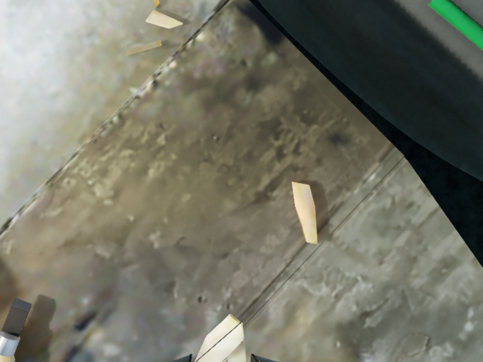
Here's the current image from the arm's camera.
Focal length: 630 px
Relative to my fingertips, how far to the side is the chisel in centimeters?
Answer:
Left: 8.0 cm
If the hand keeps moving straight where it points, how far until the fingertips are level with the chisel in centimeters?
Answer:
2.4 cm
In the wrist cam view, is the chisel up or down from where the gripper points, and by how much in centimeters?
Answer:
Up: 0.3 cm
